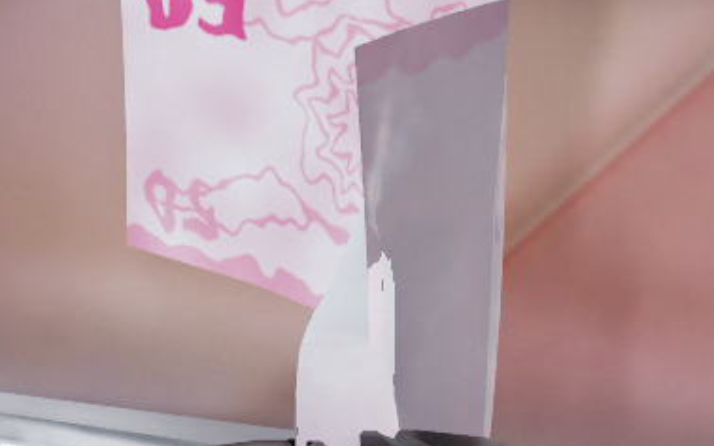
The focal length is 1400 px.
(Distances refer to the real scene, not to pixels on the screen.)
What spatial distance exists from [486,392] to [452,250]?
0.020 meters

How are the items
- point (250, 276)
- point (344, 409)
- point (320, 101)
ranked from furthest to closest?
point (250, 276) → point (320, 101) → point (344, 409)

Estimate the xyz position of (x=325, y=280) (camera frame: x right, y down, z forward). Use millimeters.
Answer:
(-5, 9, 227)

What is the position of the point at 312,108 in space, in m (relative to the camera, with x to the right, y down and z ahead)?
(-0.007, -0.018, 0.221)

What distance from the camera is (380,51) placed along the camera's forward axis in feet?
0.396

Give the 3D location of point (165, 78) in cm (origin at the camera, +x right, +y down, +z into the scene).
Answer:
(-3.3, -2.5, 24.2)

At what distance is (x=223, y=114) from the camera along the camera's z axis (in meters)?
0.236

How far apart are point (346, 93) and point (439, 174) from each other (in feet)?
0.261

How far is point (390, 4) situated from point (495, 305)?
2.48 inches

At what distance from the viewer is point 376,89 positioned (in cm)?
12.1

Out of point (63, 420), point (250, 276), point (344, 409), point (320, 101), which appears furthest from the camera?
point (63, 420)

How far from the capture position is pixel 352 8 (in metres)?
0.209

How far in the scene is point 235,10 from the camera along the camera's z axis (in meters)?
0.228

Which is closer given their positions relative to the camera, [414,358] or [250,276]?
[414,358]

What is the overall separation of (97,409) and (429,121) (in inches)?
10.06

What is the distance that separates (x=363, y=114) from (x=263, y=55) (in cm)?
11.1

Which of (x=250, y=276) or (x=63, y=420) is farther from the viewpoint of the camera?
(x=63, y=420)

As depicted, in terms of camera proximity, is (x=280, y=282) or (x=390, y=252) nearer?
(x=390, y=252)

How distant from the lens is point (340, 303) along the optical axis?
0.127 m

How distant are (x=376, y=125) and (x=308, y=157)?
103mm

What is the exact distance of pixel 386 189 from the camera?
0.130m

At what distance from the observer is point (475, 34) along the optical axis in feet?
0.450

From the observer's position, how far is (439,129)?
5.31 inches
